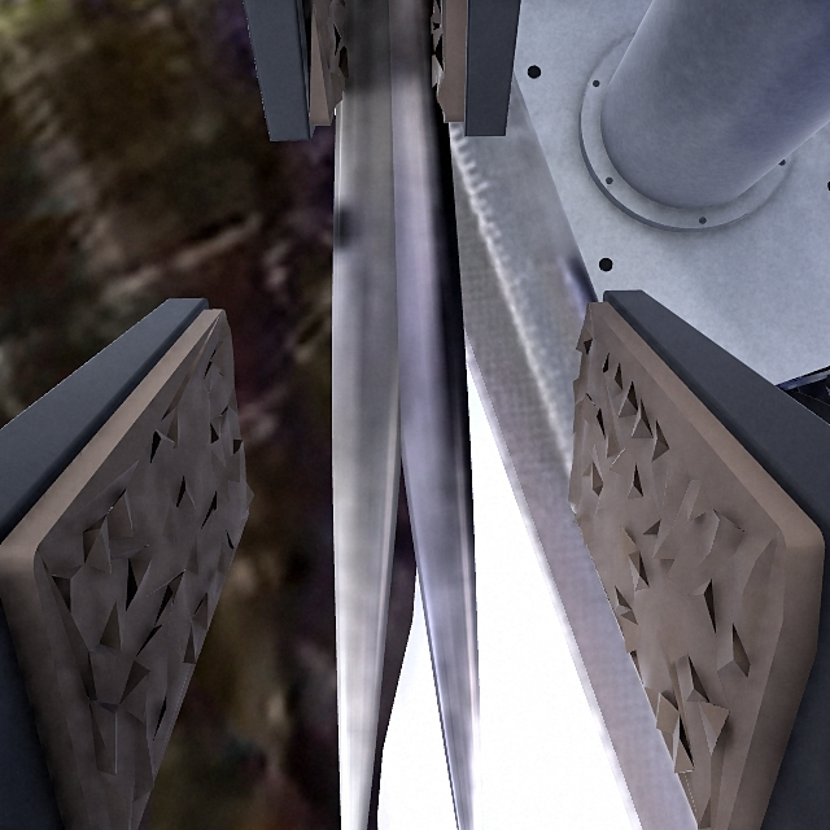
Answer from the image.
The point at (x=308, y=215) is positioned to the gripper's left.
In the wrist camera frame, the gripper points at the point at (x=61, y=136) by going up.
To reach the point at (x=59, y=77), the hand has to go left.
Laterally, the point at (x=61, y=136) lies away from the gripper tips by eighty-one millimetres left.
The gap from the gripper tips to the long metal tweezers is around six millimetres.
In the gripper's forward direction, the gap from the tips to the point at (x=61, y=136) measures one hundred sixteen millimetres.
